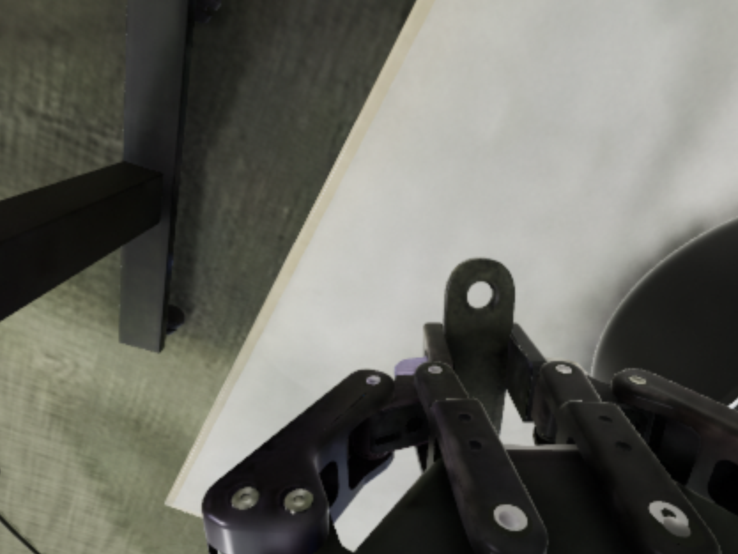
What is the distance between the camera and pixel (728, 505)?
3.6 in
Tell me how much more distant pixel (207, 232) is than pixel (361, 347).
17.9 in
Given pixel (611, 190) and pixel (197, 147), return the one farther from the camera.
Pixel (197, 147)
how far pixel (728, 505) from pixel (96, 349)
40.8 in
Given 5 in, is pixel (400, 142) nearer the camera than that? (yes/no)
No
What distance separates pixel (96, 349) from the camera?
35.2 in
